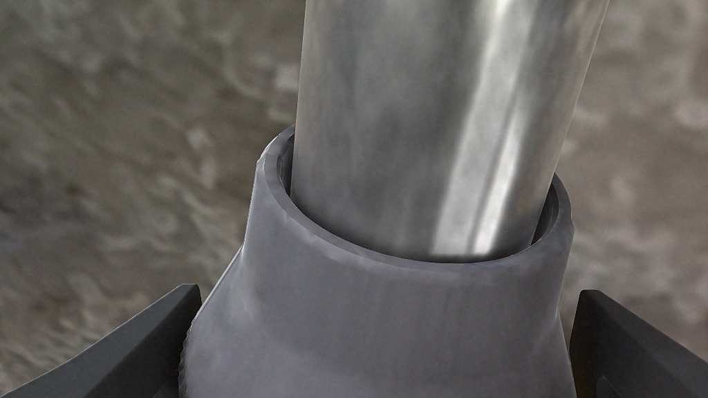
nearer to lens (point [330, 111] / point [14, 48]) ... point [330, 111]
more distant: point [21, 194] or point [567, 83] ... point [21, 194]
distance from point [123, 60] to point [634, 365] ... 11.1 cm
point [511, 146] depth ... 6.6 cm
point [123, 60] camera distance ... 14.1 cm
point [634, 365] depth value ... 9.1 cm
